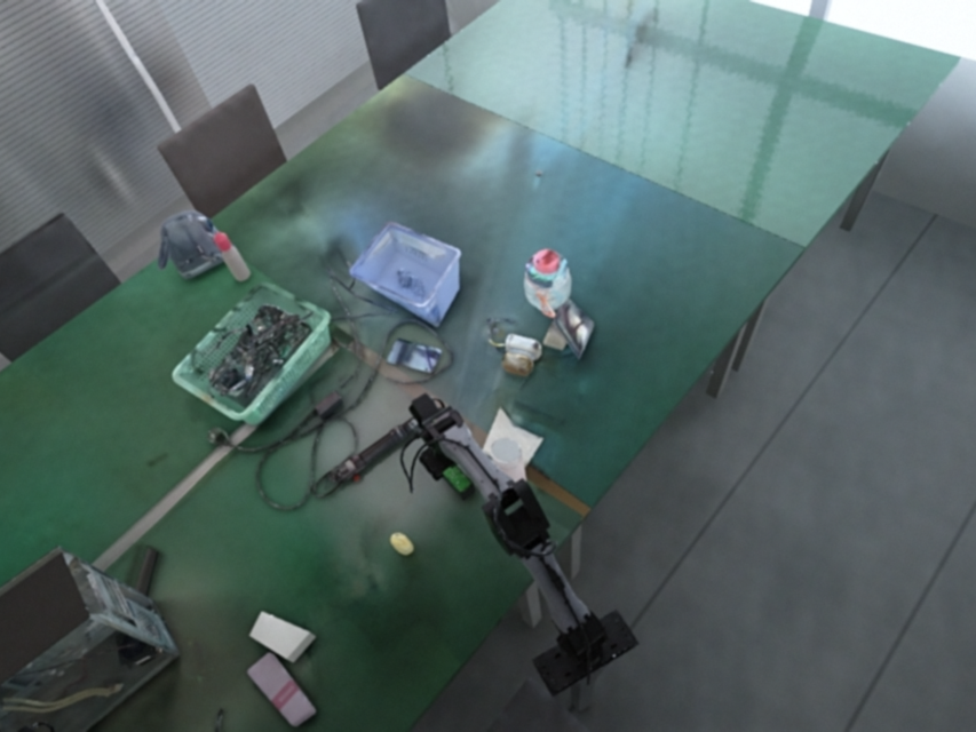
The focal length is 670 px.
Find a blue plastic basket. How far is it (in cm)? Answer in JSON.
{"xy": [401, 265], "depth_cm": 206.0}
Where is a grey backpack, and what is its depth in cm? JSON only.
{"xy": [191, 230], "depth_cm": 204.3}
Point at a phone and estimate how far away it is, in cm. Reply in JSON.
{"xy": [418, 363], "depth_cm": 183.9}
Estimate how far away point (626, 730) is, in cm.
195.0
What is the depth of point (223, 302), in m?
2.091
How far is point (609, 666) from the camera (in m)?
2.049
